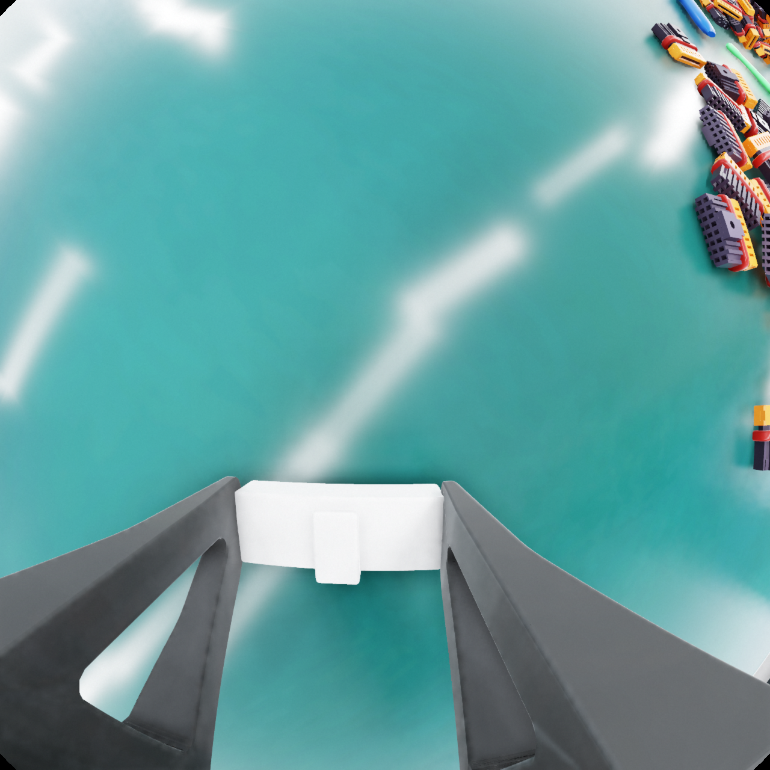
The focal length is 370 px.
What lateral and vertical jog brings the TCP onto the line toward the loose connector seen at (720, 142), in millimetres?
186 to the right, 130 up
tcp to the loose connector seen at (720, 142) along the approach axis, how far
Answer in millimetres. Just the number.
85
